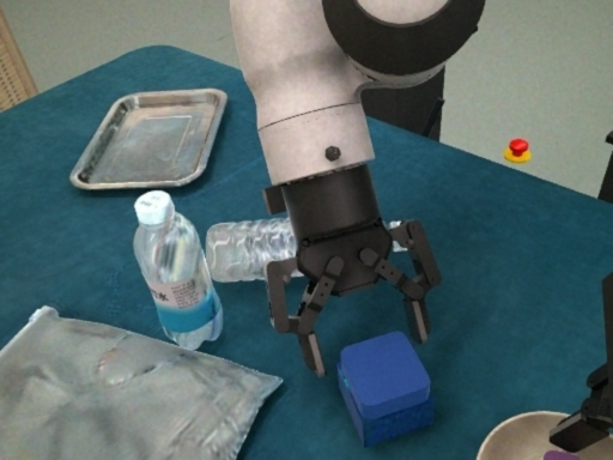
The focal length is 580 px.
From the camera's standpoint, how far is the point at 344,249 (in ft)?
1.56

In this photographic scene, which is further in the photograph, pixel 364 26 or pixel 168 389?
pixel 168 389

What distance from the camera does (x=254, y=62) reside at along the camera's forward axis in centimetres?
44.2

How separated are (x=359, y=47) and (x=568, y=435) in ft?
0.98

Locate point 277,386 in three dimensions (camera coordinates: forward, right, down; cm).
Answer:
(52.0, -2.6, 14.1)

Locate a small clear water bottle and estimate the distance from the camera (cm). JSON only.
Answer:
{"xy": [164, 244], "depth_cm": 47.8}

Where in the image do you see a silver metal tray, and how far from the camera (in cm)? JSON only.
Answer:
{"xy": [187, 132], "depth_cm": 87.6}

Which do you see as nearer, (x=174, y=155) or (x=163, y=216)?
(x=163, y=216)

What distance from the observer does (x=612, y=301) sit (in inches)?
11.71

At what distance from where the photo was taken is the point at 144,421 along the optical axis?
48.7cm

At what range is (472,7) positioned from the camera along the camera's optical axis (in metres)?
0.34

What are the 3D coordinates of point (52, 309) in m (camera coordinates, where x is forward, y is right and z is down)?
(0.607, -0.268, 0.084)

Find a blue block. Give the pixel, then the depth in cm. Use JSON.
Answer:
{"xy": [371, 399], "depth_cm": 44.9}

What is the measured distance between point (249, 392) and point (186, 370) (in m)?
0.06

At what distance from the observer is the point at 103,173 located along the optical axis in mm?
815

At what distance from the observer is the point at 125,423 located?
19.23 inches

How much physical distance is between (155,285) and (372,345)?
7.70 inches

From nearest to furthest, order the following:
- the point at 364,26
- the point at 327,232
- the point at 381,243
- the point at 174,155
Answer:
1. the point at 364,26
2. the point at 327,232
3. the point at 381,243
4. the point at 174,155

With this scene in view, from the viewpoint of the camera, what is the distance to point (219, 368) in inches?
20.56

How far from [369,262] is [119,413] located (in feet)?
0.82
